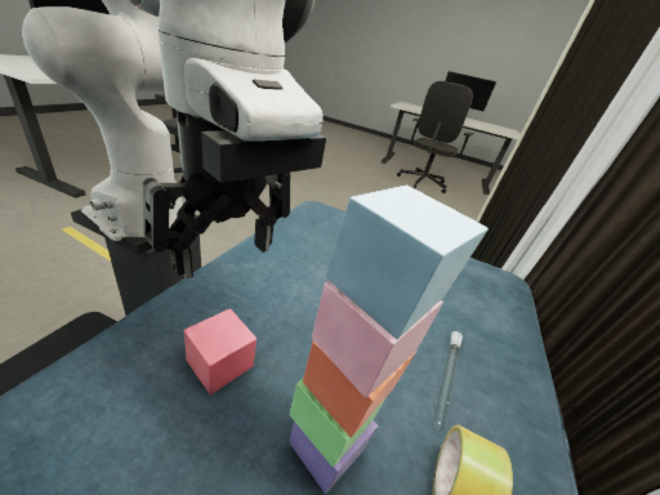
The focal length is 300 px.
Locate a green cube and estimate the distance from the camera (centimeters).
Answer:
(308,419), 30.9 centimeters

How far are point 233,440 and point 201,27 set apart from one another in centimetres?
42.2

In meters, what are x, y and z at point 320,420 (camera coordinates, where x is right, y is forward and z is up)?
(-0.009, 0.291, -0.170)

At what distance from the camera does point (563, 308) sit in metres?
0.716

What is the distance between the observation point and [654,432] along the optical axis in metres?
0.559

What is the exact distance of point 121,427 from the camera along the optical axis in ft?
1.181

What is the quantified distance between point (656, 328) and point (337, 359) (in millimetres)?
698

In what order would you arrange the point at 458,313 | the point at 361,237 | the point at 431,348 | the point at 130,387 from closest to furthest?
1. the point at 361,237
2. the point at 130,387
3. the point at 431,348
4. the point at 458,313

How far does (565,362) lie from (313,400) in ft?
2.417

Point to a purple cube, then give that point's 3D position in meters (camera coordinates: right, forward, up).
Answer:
(317,459), at (-0.014, 0.329, -0.235)

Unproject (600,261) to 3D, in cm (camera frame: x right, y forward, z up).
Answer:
(58.7, 64.7, -2.9)

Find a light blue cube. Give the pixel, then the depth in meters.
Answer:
(398, 284), 0.181 meters

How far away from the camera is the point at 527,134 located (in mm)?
1078

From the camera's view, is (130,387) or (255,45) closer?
(255,45)

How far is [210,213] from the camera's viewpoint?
0.273m

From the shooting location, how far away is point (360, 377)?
0.745ft

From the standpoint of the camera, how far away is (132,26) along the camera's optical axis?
0.479 m

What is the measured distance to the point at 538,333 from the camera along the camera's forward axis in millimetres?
646

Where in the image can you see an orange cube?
(343, 396)

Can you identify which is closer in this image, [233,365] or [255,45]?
[255,45]

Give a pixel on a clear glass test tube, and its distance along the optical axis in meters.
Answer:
[441, 407], 0.439 meters

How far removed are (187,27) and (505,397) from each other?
626mm

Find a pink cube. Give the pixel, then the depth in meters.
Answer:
(364, 364), 0.219 meters
